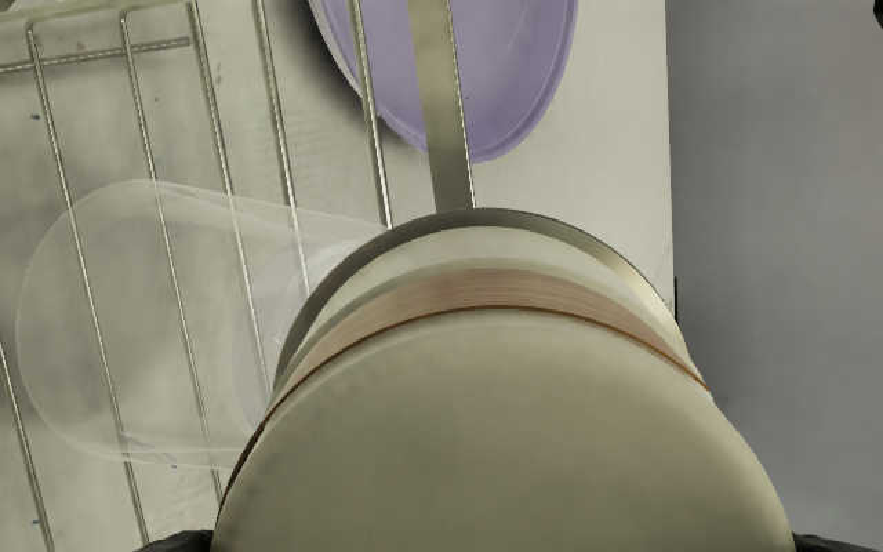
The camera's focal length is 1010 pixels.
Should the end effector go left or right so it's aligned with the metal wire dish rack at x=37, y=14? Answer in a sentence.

Compared with the jaws, the metal wire dish rack at x=37, y=14 is off to the left.

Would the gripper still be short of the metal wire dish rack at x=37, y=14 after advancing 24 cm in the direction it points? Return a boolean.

false

